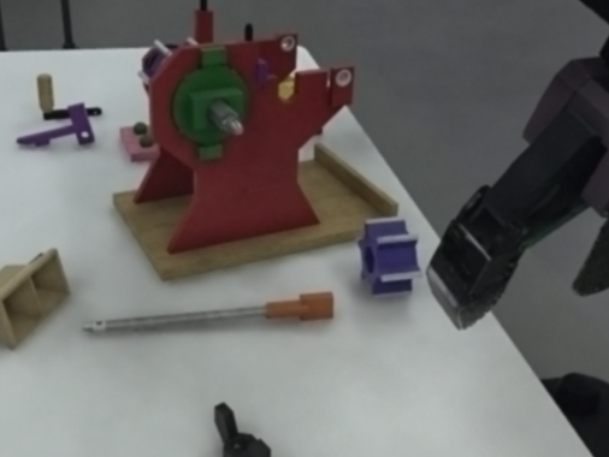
Query: Less than 300 mm between the lens and point x=17, y=383?
Result: no
Query: please estimate depth for the hopper at pixel x=22, y=301
(in millimeters)
Result: 705 mm
Query: depth check: the spindle at pixel x=302, y=308 beyond point x=545, y=349?
Result: no
Query: camera to point x=590, y=407 distance pls
(in millimeters)
Result: 1360 mm
Query: Report the depth value at the bearing plate at pixel x=207, y=83. (in millimeters)
Result: 729 mm
Query: Estimate the camera's range to point x=308, y=377. (in millimeters)
Result: 671 mm
Query: What distance separates point x=190, y=450 from the camera (millimeters)?
Result: 593 mm
